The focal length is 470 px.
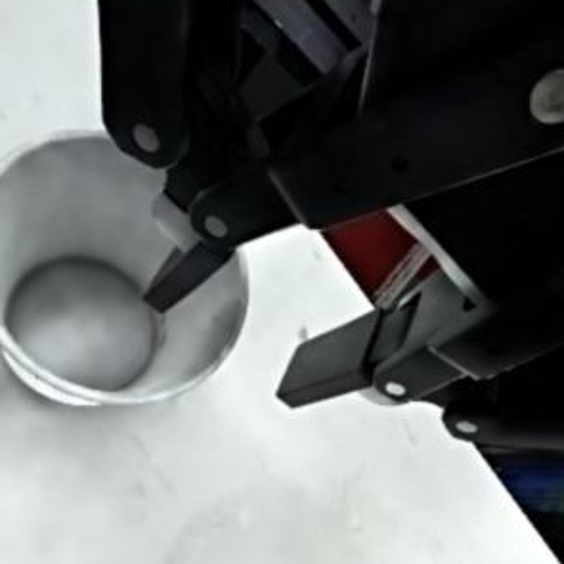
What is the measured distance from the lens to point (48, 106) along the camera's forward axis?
0.216 meters

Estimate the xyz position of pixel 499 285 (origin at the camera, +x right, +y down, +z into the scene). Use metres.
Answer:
(0.035, 0.002, 0.082)

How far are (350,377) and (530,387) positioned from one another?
0.137 feet

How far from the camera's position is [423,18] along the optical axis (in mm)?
62

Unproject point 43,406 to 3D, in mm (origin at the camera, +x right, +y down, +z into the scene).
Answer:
(-95, 51, 175)

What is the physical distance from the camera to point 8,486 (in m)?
0.160

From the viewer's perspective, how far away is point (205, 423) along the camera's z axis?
8.13 inches

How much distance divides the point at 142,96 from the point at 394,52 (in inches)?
1.47

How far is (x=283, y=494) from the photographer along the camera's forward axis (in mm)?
215

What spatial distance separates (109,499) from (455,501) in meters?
0.208

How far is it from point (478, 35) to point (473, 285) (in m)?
0.037

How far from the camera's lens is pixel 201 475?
0.649ft

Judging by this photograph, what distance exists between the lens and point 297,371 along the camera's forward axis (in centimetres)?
14.0

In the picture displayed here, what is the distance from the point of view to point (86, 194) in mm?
153

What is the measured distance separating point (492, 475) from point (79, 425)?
0.841ft

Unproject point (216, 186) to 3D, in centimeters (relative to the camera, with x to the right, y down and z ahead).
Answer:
(-1.2, -1.5, 9.1)

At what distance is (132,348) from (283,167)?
5.66 inches

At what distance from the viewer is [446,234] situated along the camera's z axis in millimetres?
79
